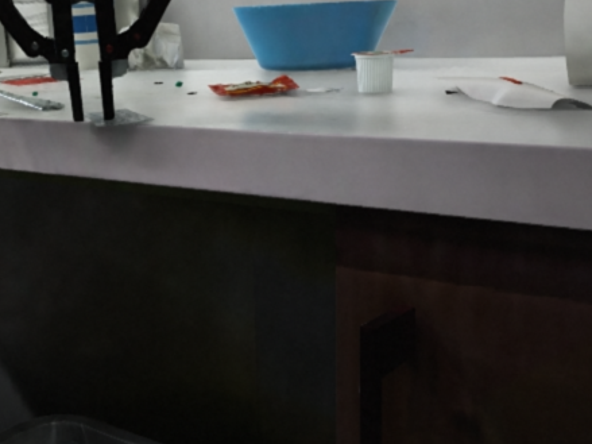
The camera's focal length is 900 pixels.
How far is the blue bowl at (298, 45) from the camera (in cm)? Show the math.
True span ≈ 14.1 cm
Edges: (246, 40), (382, 33)
Span in pixels = √((382 − 246)² + (40 − 33)²) = 136 px
Distance from the camera = focal length × true span / span in pixels = 900 × 14.1 / 136 = 93.3 cm
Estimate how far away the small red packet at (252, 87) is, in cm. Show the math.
True span ≈ 6.8 cm
Edges: (214, 92), (295, 82)
Span in pixels = √((295 − 214)² + (92 − 82)²) = 82 px
Distance from the camera = focal length × true span / span in pixels = 900 × 6.8 / 82 = 74.6 cm
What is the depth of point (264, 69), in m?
0.98
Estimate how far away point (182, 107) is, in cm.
66.1
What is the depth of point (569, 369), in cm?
45.8
